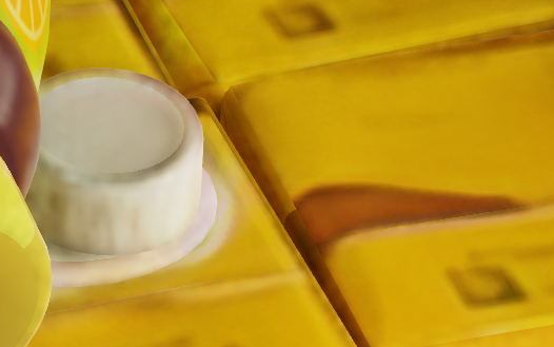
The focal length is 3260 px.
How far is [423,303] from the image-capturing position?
0.426m

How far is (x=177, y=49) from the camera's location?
467mm

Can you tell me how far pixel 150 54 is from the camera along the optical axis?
461 millimetres

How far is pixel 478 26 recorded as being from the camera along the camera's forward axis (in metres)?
0.475

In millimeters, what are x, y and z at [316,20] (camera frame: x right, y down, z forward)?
(6, -22, 472)

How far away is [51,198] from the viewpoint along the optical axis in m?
0.419

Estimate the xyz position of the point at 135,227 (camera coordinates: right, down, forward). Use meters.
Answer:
(-0.018, 0.007, 0.421)

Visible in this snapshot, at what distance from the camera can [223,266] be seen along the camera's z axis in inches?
16.80

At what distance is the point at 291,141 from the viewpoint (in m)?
0.450

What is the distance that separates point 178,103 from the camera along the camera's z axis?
0.430 meters

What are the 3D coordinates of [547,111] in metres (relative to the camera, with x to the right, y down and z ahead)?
(0.038, -0.009, 0.461)

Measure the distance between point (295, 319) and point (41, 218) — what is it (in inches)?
1.39

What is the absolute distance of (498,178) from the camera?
0.448m

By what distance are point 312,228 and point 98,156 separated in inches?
1.31
